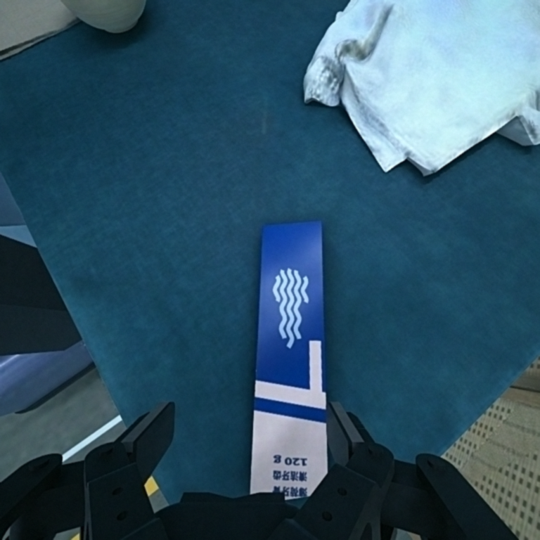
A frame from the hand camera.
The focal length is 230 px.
Which one are the fingertips closer to: the point at (367, 406) or the toothpaste box located at (297, 420)?
The toothpaste box located at (297, 420).

Which one are the fingertips closer to: the point at (248, 249) or the point at (368, 45)?
The point at (248, 249).

